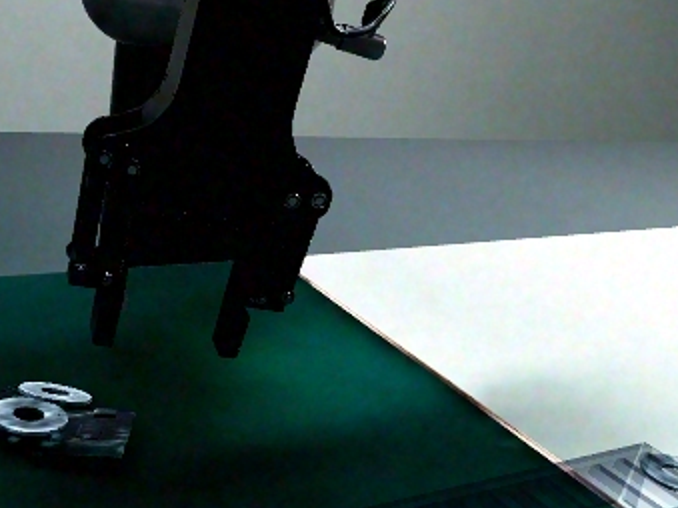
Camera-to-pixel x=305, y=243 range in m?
Maybe 0.359m.
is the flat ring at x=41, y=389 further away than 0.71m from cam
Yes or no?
No
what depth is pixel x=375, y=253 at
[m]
I'd say 0.735m.
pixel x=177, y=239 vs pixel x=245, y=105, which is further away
The farther one is pixel x=177, y=239.
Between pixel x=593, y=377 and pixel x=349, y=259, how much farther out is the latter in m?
Pixel x=349, y=259 sits 0.135m further back.
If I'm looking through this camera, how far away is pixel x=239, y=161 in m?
0.334m.
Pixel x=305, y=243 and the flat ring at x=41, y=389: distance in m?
The distance is about 0.166m.
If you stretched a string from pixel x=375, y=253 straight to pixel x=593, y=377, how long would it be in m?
Close to 0.215m.
